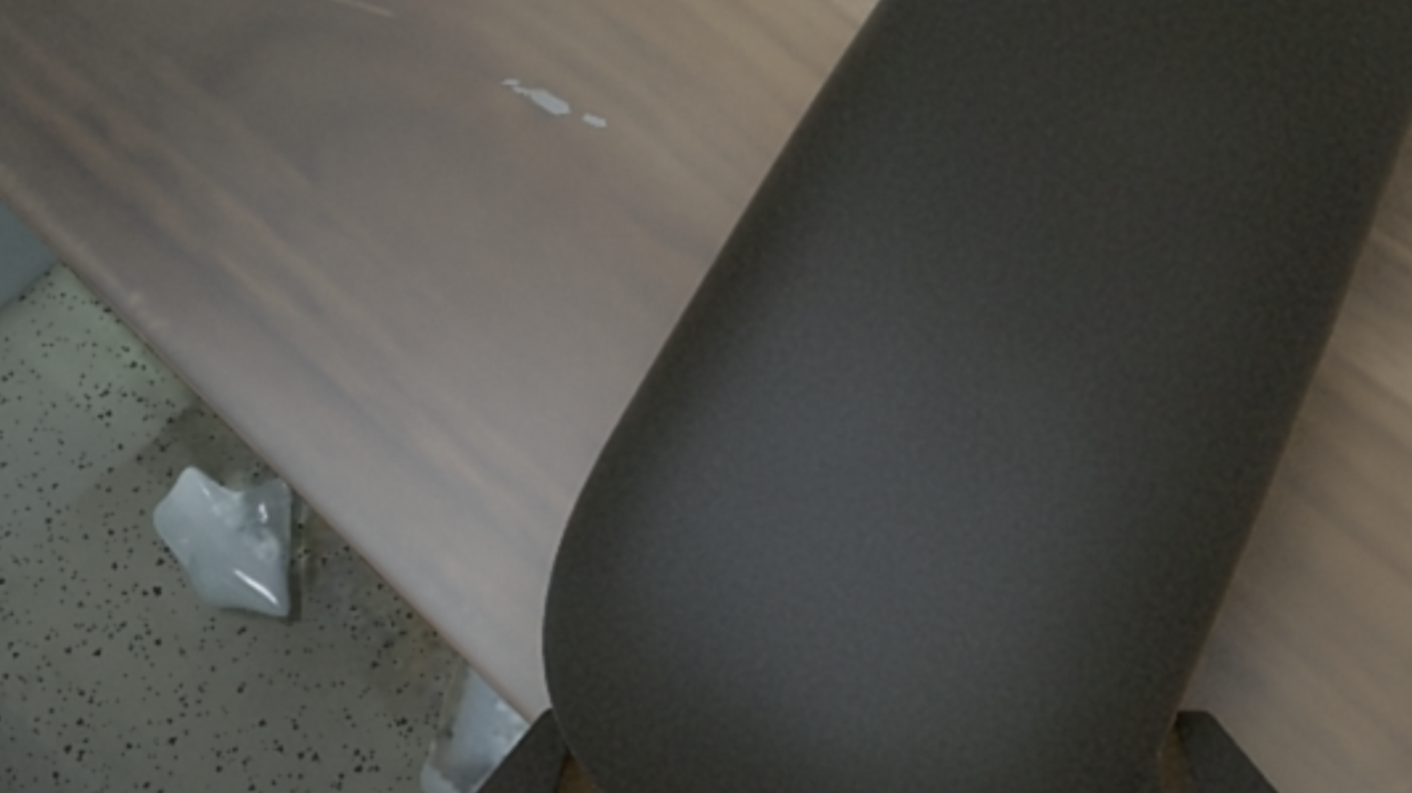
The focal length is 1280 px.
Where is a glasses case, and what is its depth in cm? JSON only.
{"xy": [762, 633], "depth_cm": 11.5}
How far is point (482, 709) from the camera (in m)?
0.888
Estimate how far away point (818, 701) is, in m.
0.113
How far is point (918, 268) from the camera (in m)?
0.127
